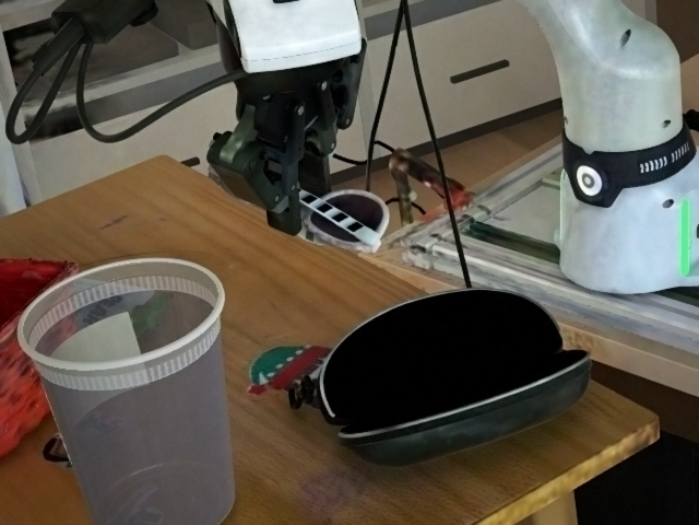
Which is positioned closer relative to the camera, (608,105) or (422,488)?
(422,488)

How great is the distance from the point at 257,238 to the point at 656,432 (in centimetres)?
40.2

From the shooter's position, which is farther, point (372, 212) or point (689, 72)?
point (689, 72)

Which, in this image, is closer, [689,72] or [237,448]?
[237,448]

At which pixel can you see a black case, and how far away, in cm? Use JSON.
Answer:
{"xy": [517, 365], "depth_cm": 102.8}

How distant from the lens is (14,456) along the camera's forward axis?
1078mm

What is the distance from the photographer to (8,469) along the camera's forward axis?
106.6cm

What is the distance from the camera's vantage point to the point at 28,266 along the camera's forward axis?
1.12m

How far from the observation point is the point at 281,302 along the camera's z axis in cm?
121.3

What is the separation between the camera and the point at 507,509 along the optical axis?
0.97 meters

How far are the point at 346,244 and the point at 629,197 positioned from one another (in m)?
0.58

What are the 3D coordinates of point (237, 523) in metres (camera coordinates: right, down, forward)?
(-0.066, 0.153, 0.984)

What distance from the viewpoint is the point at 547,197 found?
5.966ft

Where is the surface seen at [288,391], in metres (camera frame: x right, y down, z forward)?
(-0.039, 0.083, 1.087)

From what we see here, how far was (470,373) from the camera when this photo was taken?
101.9 centimetres

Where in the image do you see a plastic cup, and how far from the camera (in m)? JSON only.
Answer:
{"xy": [149, 365], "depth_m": 0.897}

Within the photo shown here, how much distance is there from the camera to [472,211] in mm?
1790

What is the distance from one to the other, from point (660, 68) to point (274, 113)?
25.14 inches

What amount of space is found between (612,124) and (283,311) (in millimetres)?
464
